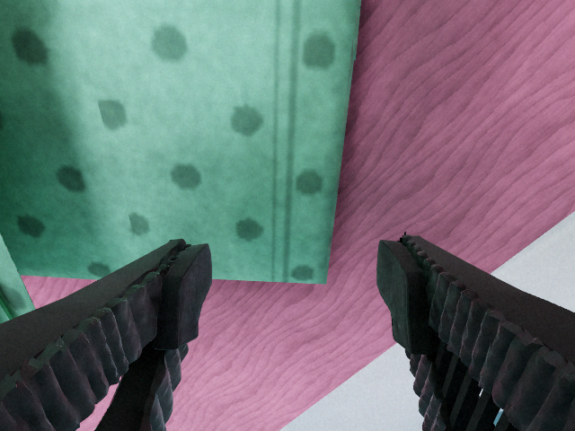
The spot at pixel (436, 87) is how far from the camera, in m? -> 0.11
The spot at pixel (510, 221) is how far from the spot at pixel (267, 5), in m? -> 0.11
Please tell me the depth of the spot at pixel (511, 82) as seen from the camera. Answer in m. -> 0.11
